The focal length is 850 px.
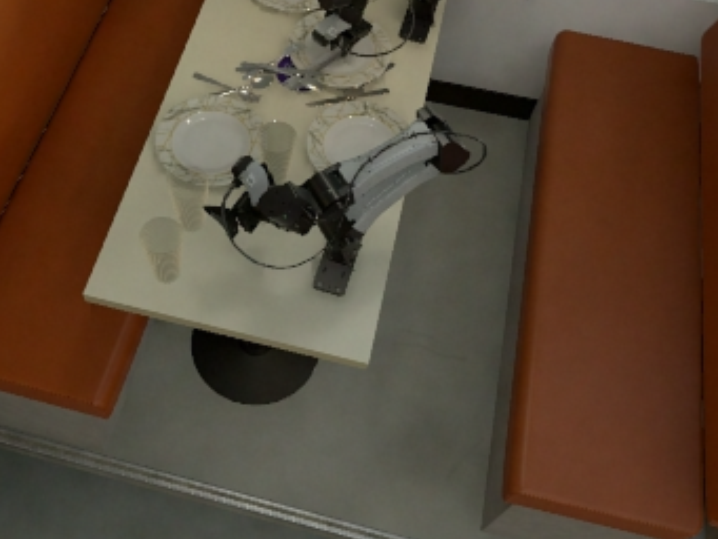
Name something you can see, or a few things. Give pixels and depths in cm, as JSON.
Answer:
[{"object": "clear ribbed glass", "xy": [188, 188], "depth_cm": 176.2}, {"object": "padded backrest", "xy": [49, 5], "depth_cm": 208.5}]

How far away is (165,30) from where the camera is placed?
2.46 meters

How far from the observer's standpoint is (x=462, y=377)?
8.311 feet

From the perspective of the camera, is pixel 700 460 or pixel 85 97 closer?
pixel 700 460

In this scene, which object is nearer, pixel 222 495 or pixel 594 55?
pixel 222 495

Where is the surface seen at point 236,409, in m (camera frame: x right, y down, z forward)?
(-0.348, 0.395, 2.400)

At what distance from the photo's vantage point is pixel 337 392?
2.46 meters

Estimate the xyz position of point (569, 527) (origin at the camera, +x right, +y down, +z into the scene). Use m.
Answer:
(0.504, 0.623, 2.123)

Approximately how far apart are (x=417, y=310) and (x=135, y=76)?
3.543 feet

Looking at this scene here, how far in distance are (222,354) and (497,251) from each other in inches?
36.97

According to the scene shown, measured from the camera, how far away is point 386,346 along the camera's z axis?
2551 millimetres

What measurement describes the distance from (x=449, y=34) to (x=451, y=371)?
1.07 m

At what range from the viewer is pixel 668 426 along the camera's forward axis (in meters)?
2.06

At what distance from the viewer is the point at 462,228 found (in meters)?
2.78

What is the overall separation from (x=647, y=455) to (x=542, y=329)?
37.1cm

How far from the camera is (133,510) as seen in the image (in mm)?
2314

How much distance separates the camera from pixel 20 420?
7.231ft
